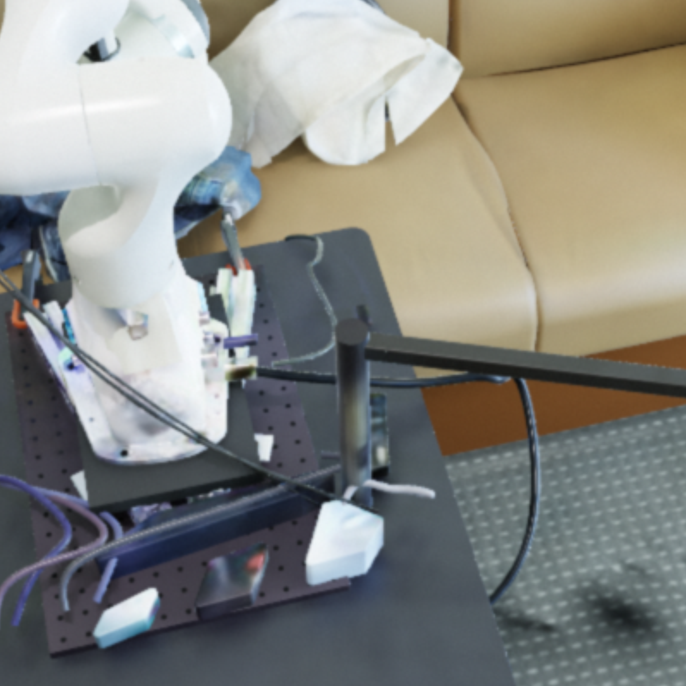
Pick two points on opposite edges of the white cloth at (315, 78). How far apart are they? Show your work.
Physical size ~ 26.8 cm
Edge pixels: (253, 18), (384, 143)
Size in pixels = sqrt((384 - 253)**2 + (143 - 18)**2) = 181 px
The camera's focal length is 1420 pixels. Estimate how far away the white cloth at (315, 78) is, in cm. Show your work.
Depth = focal length * physical size / size in pixels = 1420 * 26.8 / 181 = 210.3 cm
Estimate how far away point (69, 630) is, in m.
1.434
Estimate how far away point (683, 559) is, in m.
2.341
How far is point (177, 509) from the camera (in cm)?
146.8
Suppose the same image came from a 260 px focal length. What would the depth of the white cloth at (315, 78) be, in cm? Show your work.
Depth = focal length * physical size / size in pixels = 260 * 26.8 / 181 = 38.5 cm
